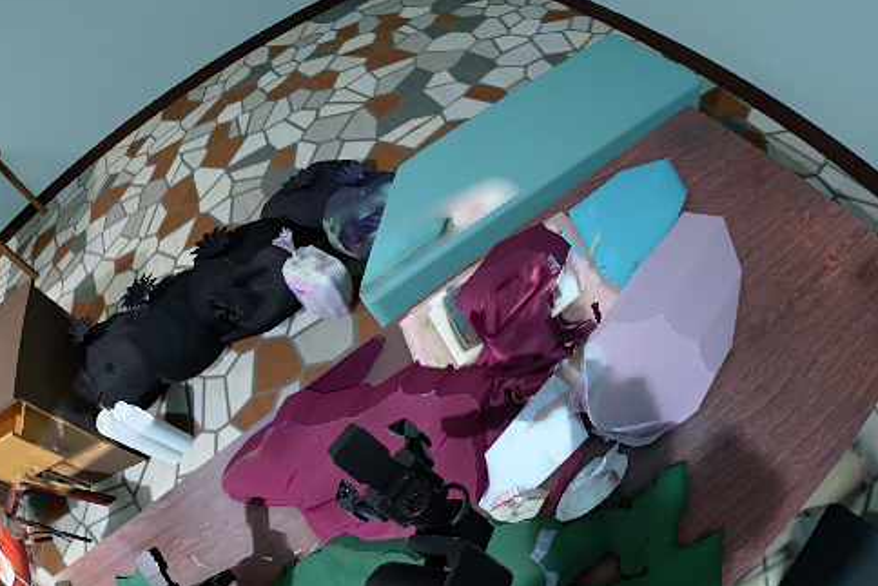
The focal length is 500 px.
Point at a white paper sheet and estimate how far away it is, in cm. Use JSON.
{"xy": [536, 443], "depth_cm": 87.5}
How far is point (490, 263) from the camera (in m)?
1.068
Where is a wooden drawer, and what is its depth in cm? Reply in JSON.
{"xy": [26, 454], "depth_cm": 118.1}
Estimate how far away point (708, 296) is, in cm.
92.8
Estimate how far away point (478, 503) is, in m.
0.830
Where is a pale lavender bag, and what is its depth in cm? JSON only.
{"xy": [670, 365], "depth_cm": 83.2}
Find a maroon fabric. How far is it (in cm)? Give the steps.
Location: (514, 271)
Opposite edges: (462, 285), (556, 369)
Apparent size = √((556 − 462)² + (369 − 285)²) = 126 px
Real size ≈ 26.6 cm
Distance = focal length × real size ÷ apparent size = 500 × 26.6 ÷ 126 = 105.6 cm
